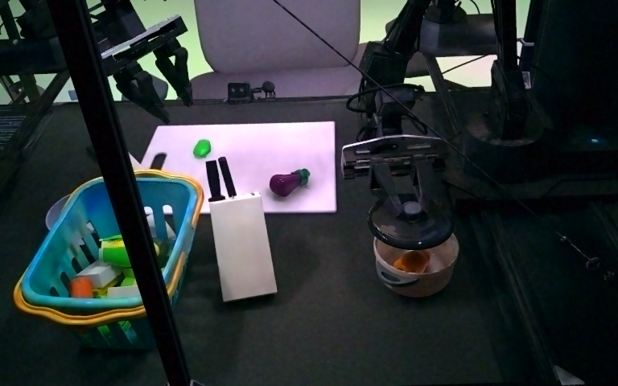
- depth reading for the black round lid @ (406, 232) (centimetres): 78.6
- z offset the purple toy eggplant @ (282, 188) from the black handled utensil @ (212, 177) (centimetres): 19.0
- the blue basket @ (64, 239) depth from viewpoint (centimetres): 80.5
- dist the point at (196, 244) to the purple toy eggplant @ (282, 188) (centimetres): 16.9
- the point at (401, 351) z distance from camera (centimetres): 77.3
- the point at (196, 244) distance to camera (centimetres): 95.0
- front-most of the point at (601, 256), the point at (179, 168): point at (601, 256)
